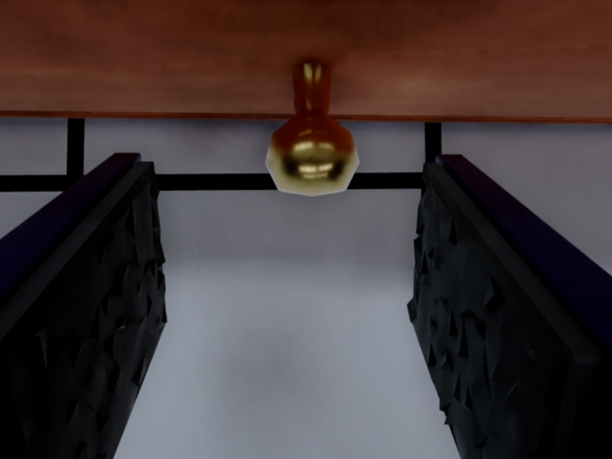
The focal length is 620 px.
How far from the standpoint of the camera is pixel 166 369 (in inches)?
4.84

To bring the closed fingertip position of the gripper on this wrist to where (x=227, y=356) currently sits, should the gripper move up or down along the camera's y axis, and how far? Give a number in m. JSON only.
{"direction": "down", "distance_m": 0.023}

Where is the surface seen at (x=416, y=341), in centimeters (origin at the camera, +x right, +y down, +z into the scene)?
(2.2, 2.2, 12.4)

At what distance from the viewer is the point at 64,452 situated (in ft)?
0.169

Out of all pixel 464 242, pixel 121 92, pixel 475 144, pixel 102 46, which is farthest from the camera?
pixel 475 144

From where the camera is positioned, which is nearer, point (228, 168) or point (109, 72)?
point (109, 72)

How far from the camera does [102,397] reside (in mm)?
62

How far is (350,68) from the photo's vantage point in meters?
0.094

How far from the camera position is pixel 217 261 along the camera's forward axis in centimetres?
12.5

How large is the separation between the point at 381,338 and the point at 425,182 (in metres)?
0.050

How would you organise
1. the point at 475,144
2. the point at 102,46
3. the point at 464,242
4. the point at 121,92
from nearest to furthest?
the point at 464,242
the point at 102,46
the point at 121,92
the point at 475,144

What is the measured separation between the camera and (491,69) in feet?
0.307

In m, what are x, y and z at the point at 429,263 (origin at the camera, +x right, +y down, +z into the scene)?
(0.016, 0.004, 0.082)

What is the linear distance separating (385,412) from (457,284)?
6.4 cm

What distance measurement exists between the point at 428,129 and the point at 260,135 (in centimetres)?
3.5

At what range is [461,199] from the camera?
0.070 metres

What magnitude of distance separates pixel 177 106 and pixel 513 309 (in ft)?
0.271

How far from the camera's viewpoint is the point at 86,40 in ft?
0.273

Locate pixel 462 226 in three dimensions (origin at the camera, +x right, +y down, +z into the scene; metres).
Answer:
(0.016, 0.000, 0.065)

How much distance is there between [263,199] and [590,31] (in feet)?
0.222

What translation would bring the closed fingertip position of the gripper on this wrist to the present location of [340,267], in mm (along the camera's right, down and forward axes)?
(9, 6, 35)

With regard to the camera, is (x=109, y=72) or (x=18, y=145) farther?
(x=18, y=145)

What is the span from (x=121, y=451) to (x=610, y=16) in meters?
0.111

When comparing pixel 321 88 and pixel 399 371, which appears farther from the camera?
pixel 399 371

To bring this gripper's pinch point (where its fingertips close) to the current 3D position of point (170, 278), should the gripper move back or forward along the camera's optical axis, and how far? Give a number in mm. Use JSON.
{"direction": "forward", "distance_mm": 34}

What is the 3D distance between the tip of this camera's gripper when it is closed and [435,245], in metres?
0.023

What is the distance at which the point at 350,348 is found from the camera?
0.124 m
